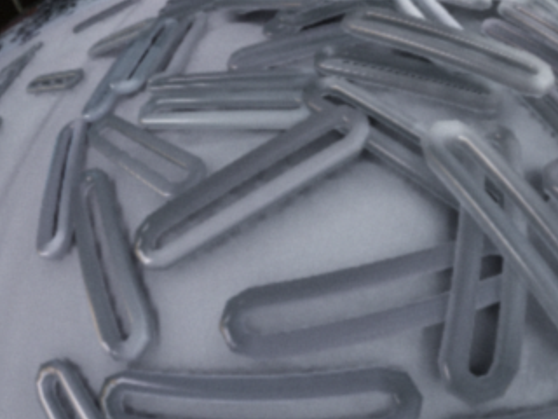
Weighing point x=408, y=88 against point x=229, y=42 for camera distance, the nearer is point x=408, y=88.
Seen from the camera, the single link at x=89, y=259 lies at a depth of 6.9 cm.
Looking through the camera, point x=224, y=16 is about 13.7 cm away.
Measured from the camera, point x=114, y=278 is 7.0 cm away.
